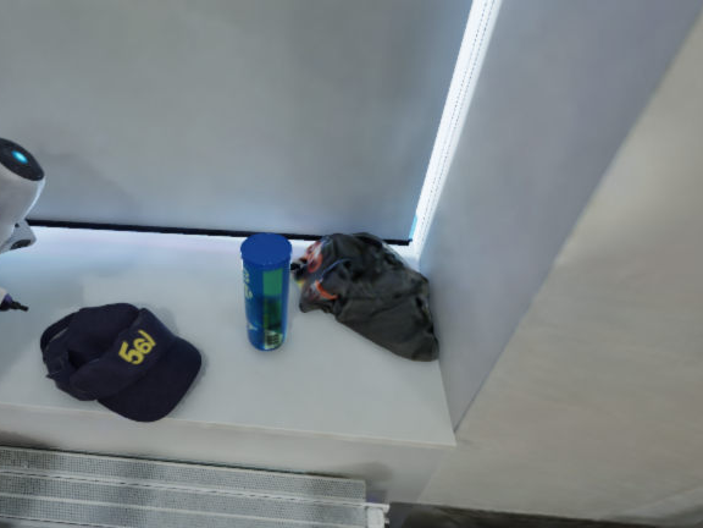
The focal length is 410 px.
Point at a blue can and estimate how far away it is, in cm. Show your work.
Position in the image: (264, 300)
Edges: (244, 305), (288, 305)
Size in the image = 288 - 244 = 44 px
True size: about 7.3 cm
Distance = focal length * true size / size in the image = 410 * 7.3 / 44 = 68.0 cm
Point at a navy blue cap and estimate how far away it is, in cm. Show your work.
Position in the image: (150, 380)
Edges: (97, 399), (143, 308)
Size in the image = sqrt((143 - 97)^2 + (399 - 308)^2) = 102 px
True size: about 15.5 cm
Distance = focal length * true size / size in the image = 410 * 15.5 / 102 = 62.3 cm
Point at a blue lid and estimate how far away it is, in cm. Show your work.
Position in the image: (253, 256)
Edges: (240, 251), (292, 251)
Size in the image = 292 - 240 = 52 px
True size: about 7.8 cm
Distance = focal length * true size / size in the image = 410 * 7.8 / 52 = 61.5 cm
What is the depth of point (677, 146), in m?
0.323
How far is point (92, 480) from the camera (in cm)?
70.4
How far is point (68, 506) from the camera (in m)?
0.669
